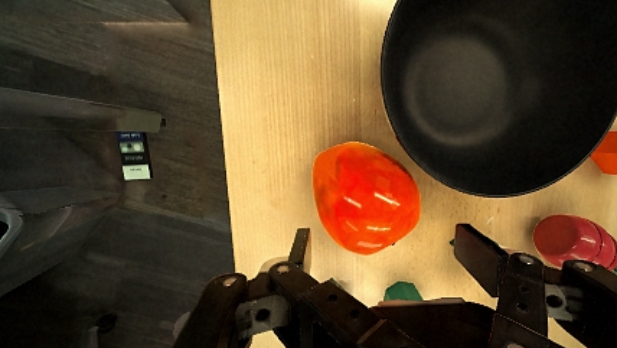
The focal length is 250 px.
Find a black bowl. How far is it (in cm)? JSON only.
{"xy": [482, 31], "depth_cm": 21.5}
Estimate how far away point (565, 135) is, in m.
0.193
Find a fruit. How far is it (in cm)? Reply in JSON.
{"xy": [376, 188], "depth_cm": 16.0}
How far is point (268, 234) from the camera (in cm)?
23.2
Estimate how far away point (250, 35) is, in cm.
20.9
